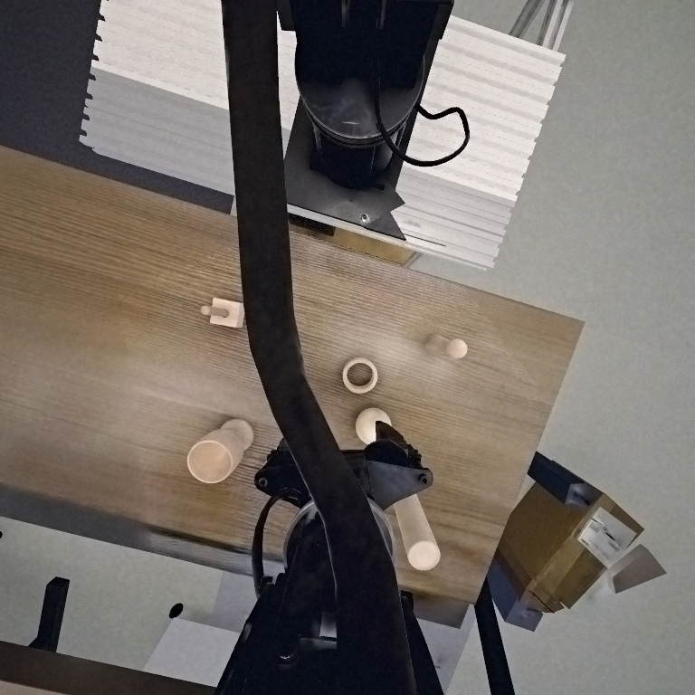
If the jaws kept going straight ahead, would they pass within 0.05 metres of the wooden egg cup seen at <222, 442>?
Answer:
No
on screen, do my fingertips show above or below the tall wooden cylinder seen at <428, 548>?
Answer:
Above
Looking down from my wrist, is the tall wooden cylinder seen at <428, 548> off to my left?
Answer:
No
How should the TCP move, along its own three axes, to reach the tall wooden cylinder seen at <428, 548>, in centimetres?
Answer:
Right 7.3 centimetres, then down 10.2 centimetres, then forward 0.9 centimetres
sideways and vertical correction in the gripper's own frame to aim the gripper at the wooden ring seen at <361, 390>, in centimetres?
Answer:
Right 1.8 centimetres, then up 2.7 centimetres
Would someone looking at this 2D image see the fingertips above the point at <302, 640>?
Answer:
Yes
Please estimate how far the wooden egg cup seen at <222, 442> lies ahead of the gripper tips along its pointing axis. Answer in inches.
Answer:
Approximately 1.3 inches
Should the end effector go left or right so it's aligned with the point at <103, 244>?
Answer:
Left
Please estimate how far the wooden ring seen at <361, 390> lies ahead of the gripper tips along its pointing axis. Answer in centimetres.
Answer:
Approximately 6.8 centimetres
